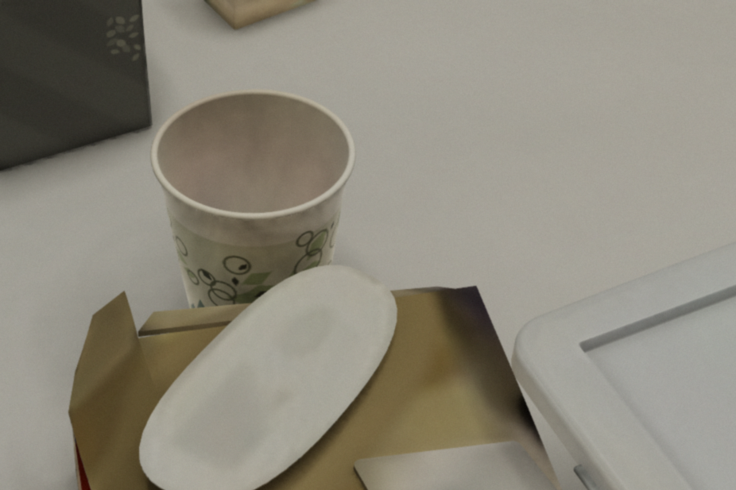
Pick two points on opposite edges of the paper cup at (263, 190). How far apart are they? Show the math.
Physical size ≈ 8.3 cm
Edge pixels: (167, 216), (353, 166)
Size in pixels = √((353 − 167)² + (216 − 166)²) = 193 px
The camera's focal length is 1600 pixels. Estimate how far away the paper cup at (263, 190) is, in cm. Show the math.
Depth = focal length × physical size / size in pixels = 1600 × 8.3 / 193 = 68.8 cm
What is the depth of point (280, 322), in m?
0.64
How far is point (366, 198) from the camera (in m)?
0.84
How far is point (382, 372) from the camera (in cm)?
63.6
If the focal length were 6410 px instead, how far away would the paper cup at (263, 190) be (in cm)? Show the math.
Depth = focal length × physical size / size in pixels = 6410 × 8.3 / 193 = 275.7 cm
